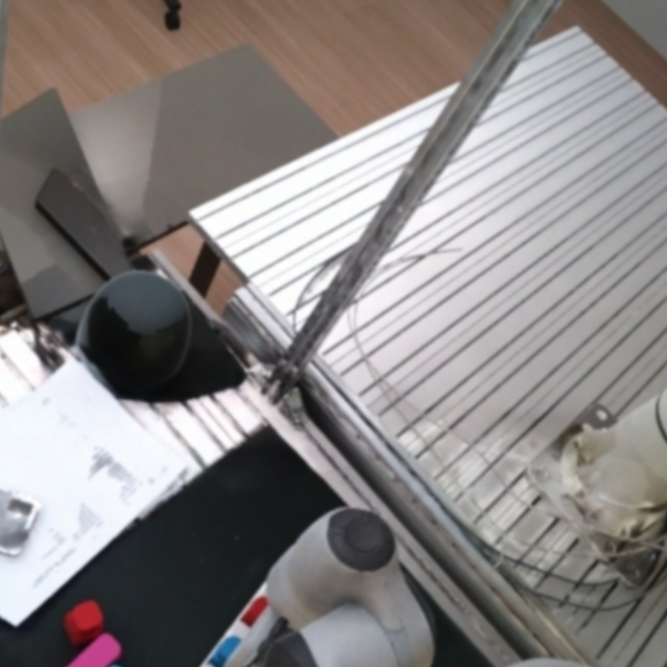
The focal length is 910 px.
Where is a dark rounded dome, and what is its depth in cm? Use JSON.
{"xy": [143, 363], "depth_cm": 120.5}
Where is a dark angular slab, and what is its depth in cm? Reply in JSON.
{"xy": [66, 198], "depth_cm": 134.5}
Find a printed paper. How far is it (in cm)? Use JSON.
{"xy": [43, 458], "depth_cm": 115.5}
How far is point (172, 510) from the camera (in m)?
1.186
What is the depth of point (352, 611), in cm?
87.5
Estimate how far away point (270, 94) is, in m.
1.702
